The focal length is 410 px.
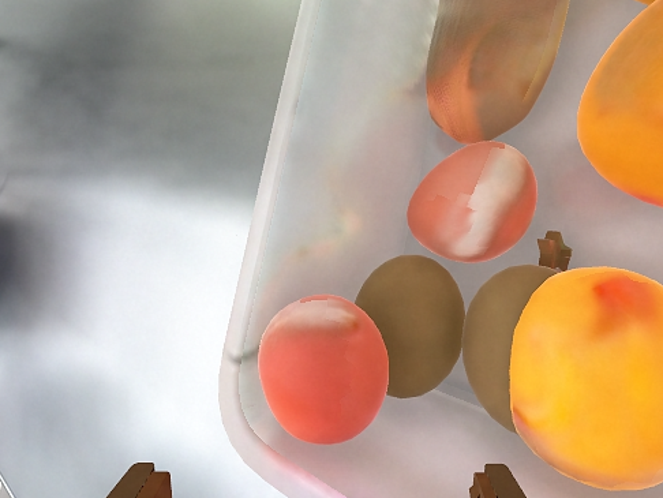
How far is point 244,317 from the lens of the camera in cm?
14.6

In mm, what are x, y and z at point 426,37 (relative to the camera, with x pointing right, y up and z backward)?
(46, 102, -188)

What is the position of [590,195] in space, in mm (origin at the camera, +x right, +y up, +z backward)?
(102, 21, -154)

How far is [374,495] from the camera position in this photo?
11.7 centimetres

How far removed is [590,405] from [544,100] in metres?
0.13

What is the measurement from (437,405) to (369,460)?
46 millimetres

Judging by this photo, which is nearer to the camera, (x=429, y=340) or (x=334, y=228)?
(x=429, y=340)

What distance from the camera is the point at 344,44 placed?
0.508ft

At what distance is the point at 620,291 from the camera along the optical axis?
10.7cm

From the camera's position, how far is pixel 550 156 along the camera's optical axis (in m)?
0.16

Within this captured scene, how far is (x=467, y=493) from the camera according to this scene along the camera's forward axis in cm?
12.1

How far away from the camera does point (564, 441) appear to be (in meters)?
0.11

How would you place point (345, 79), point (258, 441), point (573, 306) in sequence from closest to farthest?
point (573, 306)
point (258, 441)
point (345, 79)

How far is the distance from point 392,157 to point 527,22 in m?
0.07

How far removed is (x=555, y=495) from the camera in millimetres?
121

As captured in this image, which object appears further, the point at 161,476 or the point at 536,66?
the point at 536,66

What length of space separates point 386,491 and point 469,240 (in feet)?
0.28
